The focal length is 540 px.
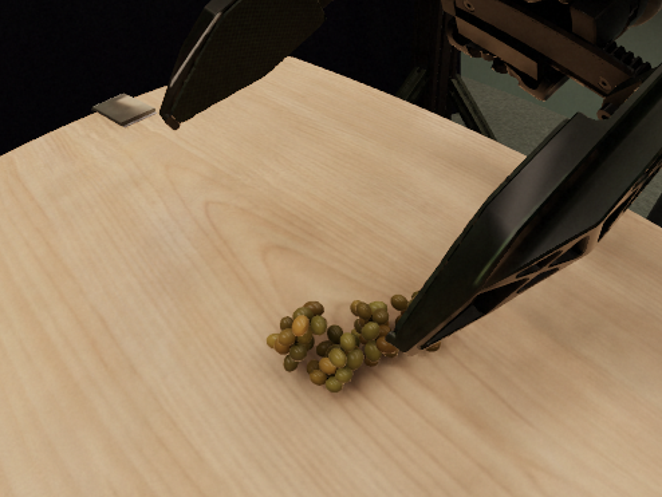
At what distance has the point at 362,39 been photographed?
59.73 inches

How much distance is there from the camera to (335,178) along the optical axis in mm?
207

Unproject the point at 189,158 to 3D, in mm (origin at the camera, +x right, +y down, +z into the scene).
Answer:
(-61, -39, 229)

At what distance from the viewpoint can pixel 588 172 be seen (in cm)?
8.8

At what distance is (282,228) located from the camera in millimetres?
182

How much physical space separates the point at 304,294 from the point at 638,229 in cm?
12.2

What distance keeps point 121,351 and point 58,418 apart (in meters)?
0.026

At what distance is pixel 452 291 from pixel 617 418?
6.3 centimetres

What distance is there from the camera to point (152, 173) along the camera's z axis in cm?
22.1

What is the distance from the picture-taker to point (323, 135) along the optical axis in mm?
237

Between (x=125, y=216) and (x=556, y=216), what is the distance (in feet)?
0.522

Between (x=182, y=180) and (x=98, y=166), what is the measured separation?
2.00 inches

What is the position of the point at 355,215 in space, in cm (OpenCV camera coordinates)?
(0.8, -1.1, 18.6)

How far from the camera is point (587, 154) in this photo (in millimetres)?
84

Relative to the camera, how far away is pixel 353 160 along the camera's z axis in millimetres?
218

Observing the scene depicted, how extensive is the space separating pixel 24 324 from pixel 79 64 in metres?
1.064

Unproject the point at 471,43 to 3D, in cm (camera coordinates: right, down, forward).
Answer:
(3.7, -6.0, 14.6)

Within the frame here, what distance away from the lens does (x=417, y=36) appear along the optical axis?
49.19 inches
